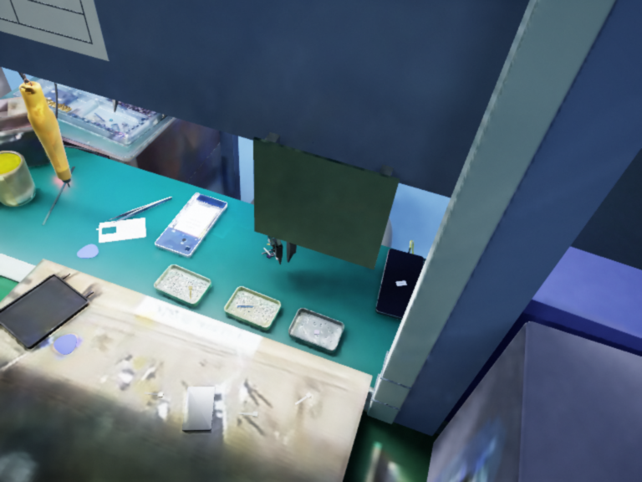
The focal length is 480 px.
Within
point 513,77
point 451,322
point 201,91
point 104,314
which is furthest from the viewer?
point 104,314

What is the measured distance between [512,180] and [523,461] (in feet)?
0.756

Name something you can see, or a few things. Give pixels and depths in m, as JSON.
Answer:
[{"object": "screw tray", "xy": [180, 295], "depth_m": 0.874}]

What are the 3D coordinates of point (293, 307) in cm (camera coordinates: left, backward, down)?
(5.0, -88.5, 12.3)

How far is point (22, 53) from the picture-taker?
546 millimetres

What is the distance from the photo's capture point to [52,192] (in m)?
1.023

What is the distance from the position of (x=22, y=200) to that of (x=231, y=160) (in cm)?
95.2

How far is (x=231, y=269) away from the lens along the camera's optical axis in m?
0.929

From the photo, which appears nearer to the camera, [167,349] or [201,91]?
[201,91]

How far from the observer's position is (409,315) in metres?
0.549

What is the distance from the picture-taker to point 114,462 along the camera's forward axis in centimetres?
64.4

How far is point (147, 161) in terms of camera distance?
138.0 cm

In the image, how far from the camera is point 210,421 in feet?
2.258

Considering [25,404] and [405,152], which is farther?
[25,404]

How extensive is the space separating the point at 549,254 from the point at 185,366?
1.822ft

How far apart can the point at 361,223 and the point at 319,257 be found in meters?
0.449

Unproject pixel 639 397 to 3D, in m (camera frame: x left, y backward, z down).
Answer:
(-0.295, -0.441, 0.144)

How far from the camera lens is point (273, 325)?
85.5cm
